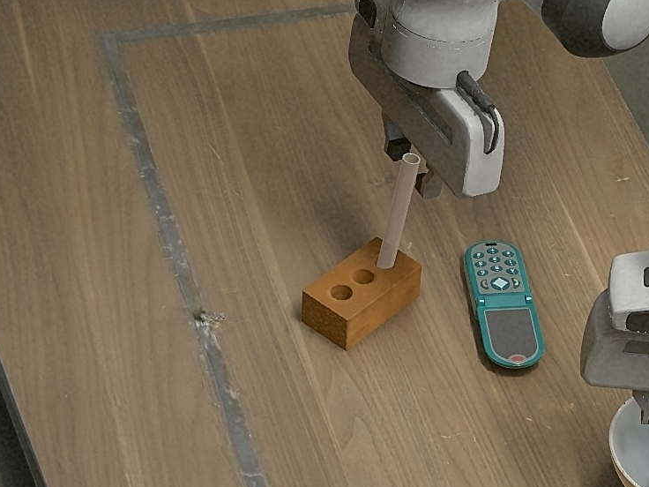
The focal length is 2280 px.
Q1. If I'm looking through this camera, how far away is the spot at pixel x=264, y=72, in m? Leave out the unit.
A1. 2.3

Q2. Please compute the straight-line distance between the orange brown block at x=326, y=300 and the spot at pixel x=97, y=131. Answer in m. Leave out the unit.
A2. 0.3

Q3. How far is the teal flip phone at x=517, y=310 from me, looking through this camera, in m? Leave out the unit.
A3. 2.0

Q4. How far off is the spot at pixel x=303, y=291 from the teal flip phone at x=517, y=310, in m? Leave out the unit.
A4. 0.2

